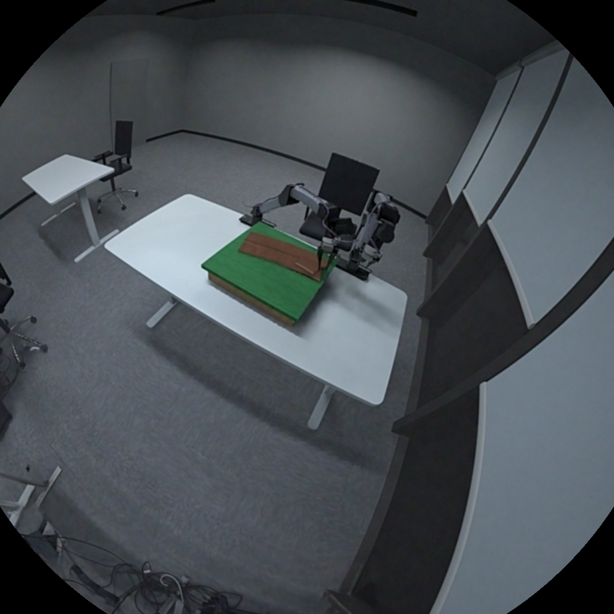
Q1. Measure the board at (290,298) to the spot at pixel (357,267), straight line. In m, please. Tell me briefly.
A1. Going straight from the board at (290,298) to the spot at pixel (357,267) covers 0.50 meters.

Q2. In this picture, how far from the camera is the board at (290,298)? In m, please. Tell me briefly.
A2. The board at (290,298) has a depth from the camera of 1.01 meters.

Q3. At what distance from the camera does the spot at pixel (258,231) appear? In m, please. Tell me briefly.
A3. The camera is separated from the spot at pixel (258,231) by 1.25 meters.

